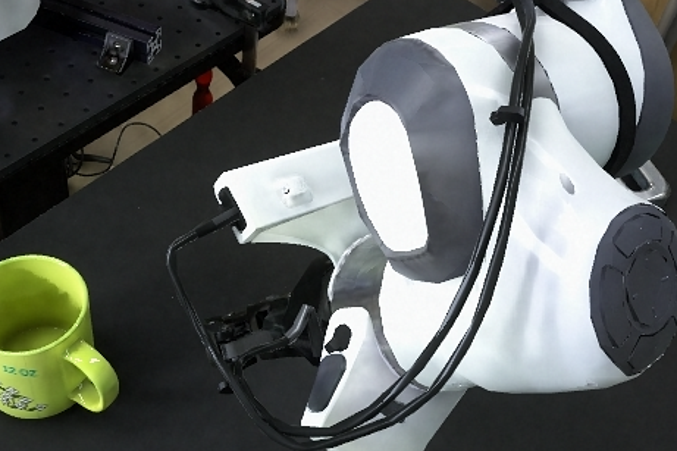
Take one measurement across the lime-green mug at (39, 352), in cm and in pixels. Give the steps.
Actual span ≈ 12.4 cm
Endpoints: (8, 258), (60, 412)
Apparent span = √((60 − 8)² + (412 − 258)²) = 163 px
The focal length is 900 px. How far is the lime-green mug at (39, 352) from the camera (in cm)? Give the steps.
Distance = focal length × actual span / apparent span = 900 × 12.4 / 163 = 68.5 cm
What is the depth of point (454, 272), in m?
0.39
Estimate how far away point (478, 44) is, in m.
0.40
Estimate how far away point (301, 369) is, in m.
0.74
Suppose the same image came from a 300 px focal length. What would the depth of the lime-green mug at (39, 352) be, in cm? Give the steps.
Distance = focal length × actual span / apparent span = 300 × 12.4 / 163 = 22.8 cm
